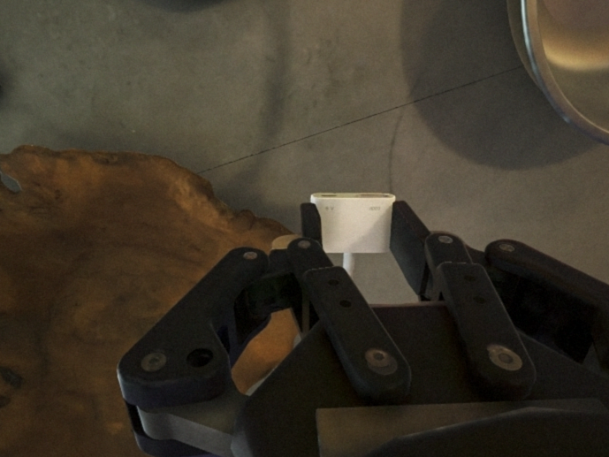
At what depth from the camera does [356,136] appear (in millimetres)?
257

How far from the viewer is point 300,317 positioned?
0.412ft

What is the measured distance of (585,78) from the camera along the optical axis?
24.1 cm

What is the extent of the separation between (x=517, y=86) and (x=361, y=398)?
258 mm

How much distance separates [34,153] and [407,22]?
8.75 inches

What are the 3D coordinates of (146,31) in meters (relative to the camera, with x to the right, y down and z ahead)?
(-0.092, -0.114, 0.215)

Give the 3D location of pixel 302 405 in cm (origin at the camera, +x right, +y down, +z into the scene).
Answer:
(0.0, 3.5, 7.2)

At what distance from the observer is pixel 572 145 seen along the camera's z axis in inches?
10.96

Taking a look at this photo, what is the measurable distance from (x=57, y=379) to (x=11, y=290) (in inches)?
3.76

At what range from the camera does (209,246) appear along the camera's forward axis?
25.4 cm

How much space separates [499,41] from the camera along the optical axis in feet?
0.788

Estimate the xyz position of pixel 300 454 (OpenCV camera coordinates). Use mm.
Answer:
(-1, 39, 63)

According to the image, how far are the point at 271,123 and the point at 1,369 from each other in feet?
0.898

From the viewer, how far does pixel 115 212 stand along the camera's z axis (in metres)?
0.228

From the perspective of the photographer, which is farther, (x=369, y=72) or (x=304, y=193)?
(x=304, y=193)

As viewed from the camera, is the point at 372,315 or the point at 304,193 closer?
the point at 372,315

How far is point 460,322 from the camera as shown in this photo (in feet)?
0.283

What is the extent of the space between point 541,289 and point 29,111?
0.282m

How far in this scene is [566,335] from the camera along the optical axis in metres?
0.114

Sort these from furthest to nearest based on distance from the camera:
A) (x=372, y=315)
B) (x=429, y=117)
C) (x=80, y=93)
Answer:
(x=429, y=117) → (x=80, y=93) → (x=372, y=315)

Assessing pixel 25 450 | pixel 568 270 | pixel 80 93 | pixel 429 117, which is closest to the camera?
pixel 568 270

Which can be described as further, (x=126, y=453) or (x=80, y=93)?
(x=126, y=453)

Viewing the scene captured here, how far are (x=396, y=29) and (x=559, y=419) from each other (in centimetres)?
23.9
